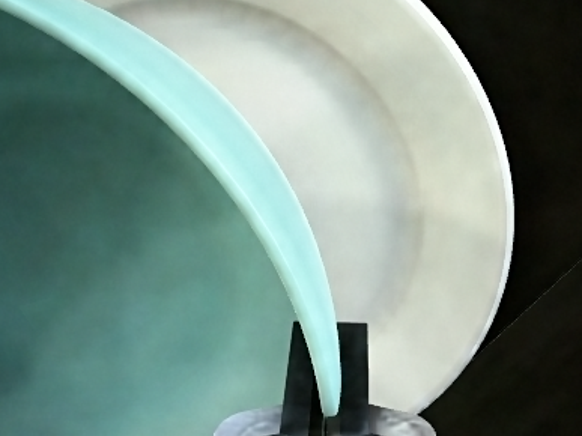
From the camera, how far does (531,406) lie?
1.11 m

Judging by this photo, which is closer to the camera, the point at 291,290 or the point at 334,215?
the point at 291,290

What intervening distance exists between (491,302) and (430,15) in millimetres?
88

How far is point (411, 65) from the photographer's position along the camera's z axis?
0.24 meters

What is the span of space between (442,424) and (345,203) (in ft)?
3.09

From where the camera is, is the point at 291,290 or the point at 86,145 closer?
the point at 291,290

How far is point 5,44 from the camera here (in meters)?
0.20

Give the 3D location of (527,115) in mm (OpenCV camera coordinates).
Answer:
(68, -30, 248)

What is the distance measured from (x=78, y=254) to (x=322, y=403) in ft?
0.34

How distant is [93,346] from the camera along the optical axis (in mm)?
242

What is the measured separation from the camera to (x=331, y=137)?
0.856ft

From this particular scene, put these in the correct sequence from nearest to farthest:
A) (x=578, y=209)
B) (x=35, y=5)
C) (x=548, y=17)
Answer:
(x=35, y=5) < (x=548, y=17) < (x=578, y=209)

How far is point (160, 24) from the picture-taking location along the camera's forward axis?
0.26 meters

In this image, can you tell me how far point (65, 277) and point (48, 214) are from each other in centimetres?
1.8

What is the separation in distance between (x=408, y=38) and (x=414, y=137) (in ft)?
0.10

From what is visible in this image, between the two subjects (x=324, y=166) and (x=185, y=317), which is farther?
(x=324, y=166)

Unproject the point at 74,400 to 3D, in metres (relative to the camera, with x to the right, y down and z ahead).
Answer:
(-0.060, 0.051, 0.249)

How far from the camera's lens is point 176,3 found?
253mm

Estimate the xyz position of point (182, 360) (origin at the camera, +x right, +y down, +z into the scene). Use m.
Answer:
(-0.029, 0.038, 0.235)

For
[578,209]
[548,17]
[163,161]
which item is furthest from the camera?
[578,209]

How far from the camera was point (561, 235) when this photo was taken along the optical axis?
26.1 centimetres

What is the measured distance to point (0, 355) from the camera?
0.819ft
